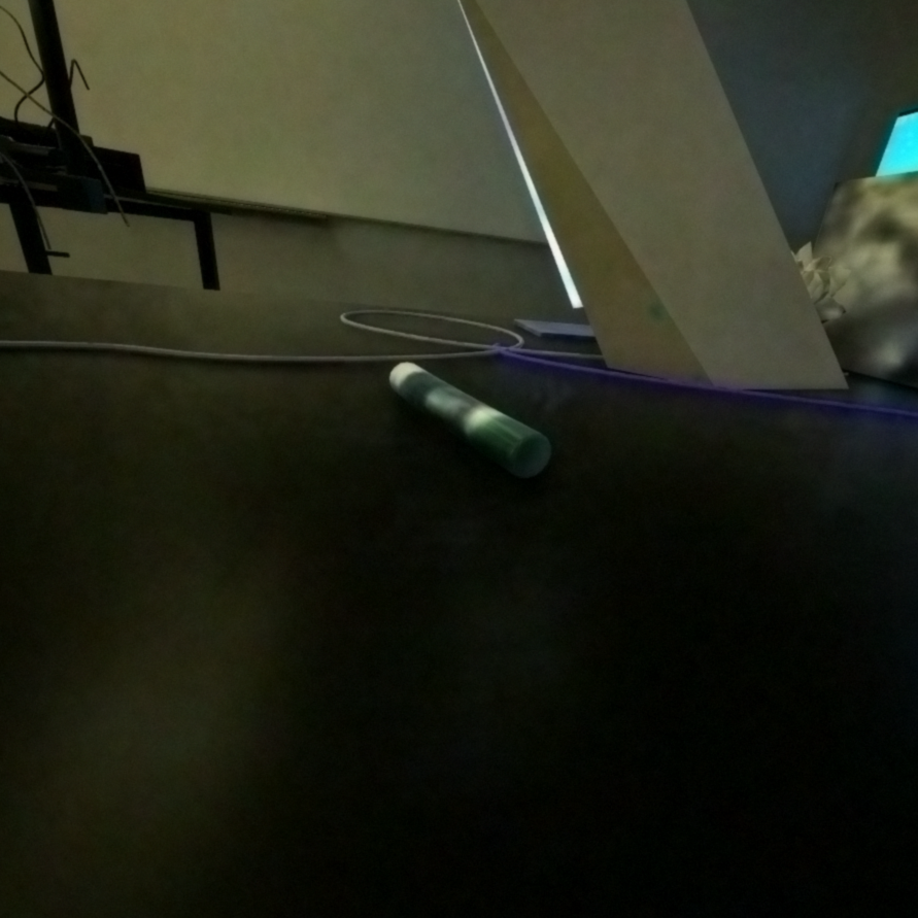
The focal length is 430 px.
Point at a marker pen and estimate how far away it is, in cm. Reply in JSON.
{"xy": [475, 416], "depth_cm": 16.6}
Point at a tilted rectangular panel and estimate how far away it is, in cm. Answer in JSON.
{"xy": [684, 223], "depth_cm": 29.3}
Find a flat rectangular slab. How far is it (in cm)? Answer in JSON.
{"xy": [548, 333], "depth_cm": 48.0}
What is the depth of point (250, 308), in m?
0.44
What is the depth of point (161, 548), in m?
0.10
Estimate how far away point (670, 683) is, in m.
0.08
